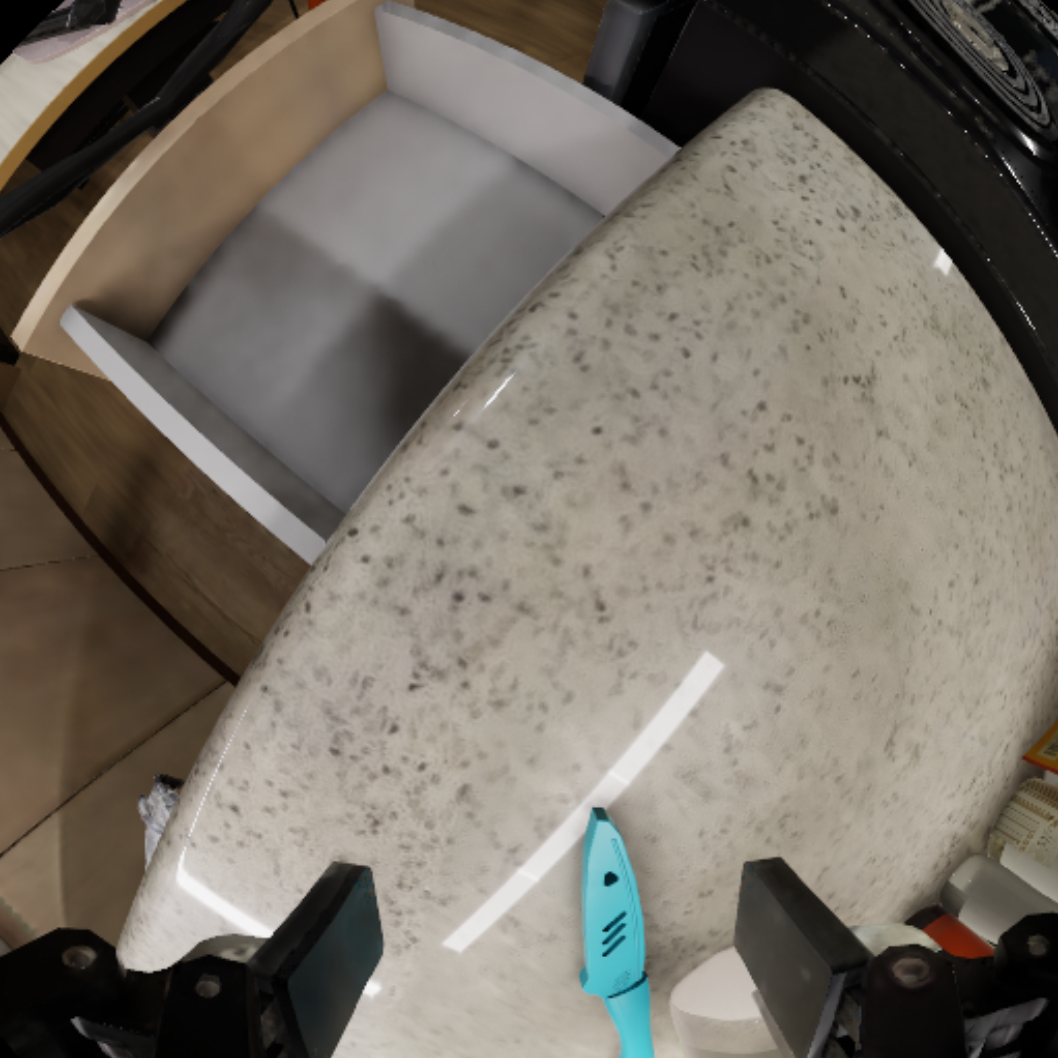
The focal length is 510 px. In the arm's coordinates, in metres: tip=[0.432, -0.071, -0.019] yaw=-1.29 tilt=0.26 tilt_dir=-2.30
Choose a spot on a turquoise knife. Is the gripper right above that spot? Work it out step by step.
Turquoise knife: pixel (622, 941)
Where the gripper would land: (525, 755)
Gap right in the picture ≈ 0.035 m
Gap up in the picture ≈ -0.086 m
Picture right, in the arm's axes = (cos(yaw), sin(yaw)) = (cos(-1.29), sin(-1.29)) = (0.277, -0.961)
Picture up, in the arm's axes = (-sin(yaw), cos(yaw)) = (0.961, 0.277)
Move = gap right * picture right + gap up * picture up = 0.035 * (0.277, -0.961) + (-0.086) * (0.961, 0.277) = (-0.073, -0.057) m
Target = tip + move = (0.432, -0.071) + (-0.073, -0.057) = (0.359, -0.128) m
Length of the move = sqrt((-0.073)^2 + (-0.057)^2) = 0.093 m
Lined up (within 0.02 m)? 0.093 >= 0.02, so no
